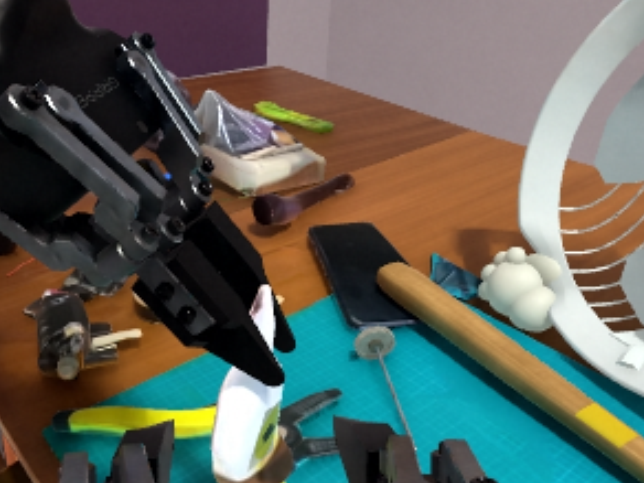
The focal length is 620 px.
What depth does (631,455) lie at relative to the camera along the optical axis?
12.90 inches

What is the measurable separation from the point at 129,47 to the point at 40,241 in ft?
0.242

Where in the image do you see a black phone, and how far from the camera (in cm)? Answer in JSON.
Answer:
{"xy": [349, 276], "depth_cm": 48.5}

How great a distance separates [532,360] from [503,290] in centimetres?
8.0

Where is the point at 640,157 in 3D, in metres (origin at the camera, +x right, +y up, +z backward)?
(0.204, 0.052, -0.433)

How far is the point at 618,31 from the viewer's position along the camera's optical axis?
433 millimetres

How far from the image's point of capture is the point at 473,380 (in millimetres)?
400

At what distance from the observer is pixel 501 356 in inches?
15.19

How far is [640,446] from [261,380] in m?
0.229

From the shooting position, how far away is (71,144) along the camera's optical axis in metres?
0.149

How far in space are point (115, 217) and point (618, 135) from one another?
1.274 ft

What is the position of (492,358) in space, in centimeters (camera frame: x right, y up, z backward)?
(10.2, -7.3, -38.8)

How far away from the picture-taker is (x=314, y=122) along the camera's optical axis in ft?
2.780

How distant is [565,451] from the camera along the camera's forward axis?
0.352 metres

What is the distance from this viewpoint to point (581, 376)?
41.3 centimetres
